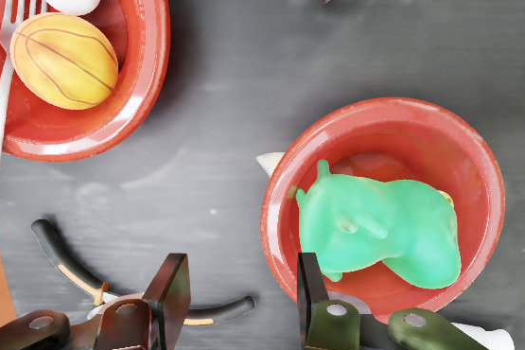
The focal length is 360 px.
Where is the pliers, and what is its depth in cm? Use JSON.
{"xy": [94, 288], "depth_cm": 32.3}
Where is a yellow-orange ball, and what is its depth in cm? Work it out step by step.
Location: (48, 62)
Edges: (33, 91), (96, 28)
Apparent size = sqrt((96 - 33)^2 + (91 - 28)^2) = 89 px
Actual size ≈ 5.7 cm
Depth = focal length * actual size / apparent size = 360 * 5.7 / 89 = 23.1 cm
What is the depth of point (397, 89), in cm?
27.9
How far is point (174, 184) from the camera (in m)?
0.31
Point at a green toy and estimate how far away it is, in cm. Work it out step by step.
Location: (422, 220)
Edges: (299, 218), (456, 230)
Apparent size = sqrt((456 - 299)^2 + (230 - 218)^2) = 157 px
Actual size ≈ 10.9 cm
Depth = focal length * actual size / apparent size = 360 * 10.9 / 157 = 25.0 cm
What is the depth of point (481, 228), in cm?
26.4
